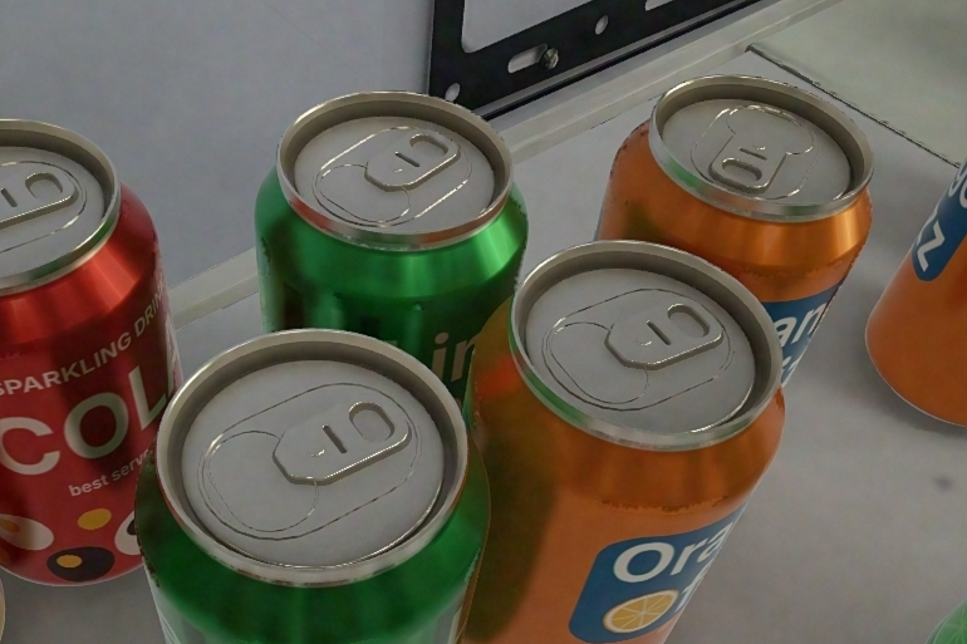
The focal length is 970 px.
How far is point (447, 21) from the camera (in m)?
0.399
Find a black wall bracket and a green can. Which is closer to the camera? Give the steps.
Black wall bracket: at (489, 69), depth ≈ 43.5 cm
Green can: at (344, 545), depth ≈ 16.0 cm
Comparison: 16.0 < 43.5
Answer: green can
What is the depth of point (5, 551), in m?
0.254
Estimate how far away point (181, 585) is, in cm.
16.2
